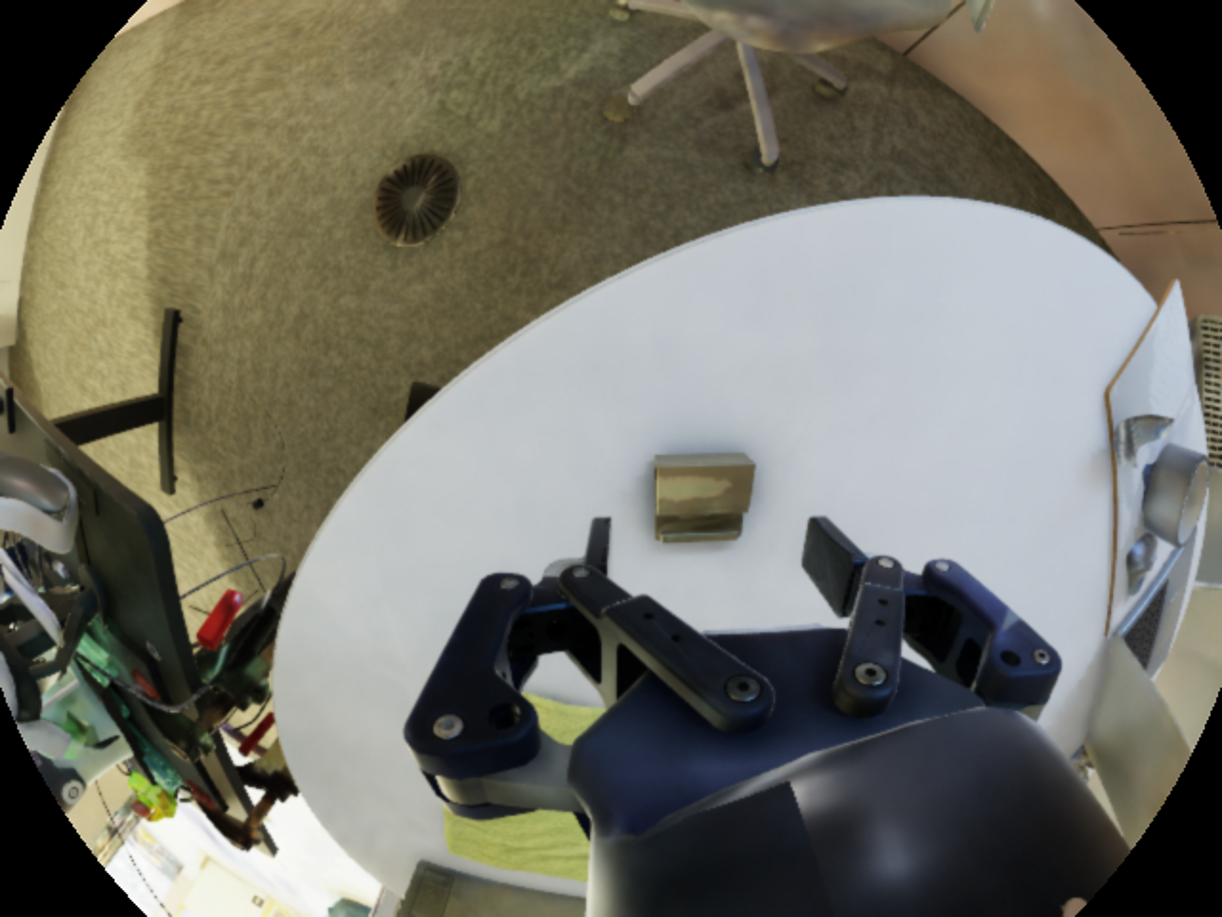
(1) Determine the physical width of the metal block. [mm] Reply in plain English.
Solution: About 43 mm, judging by the image.
(2) What distance separates the chair at (730, 20) from the camera (mm)? Reply in plain English.
Solution: 325 mm.
(3) Guess how far the metal block is from the lens. [mm] Reply in plain English.
Solution: Estimated at 195 mm.
